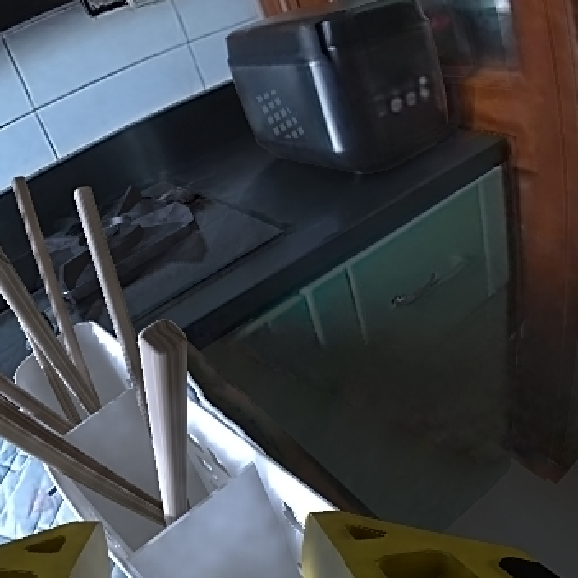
Looking through the camera, the black countertop appliance seen at (324, 96) is about 71.4 centimeters away.
In this photo, of the wooden chopstick seen at (161, 350) and point (119, 434), the more distant one is point (119, 434).
The distance between the lens and point (422, 114) is 75.0 centimeters.
From the black countertop appliance seen at (324, 96) to the wooden chopstick seen at (161, 350) it is 68.4 centimeters.
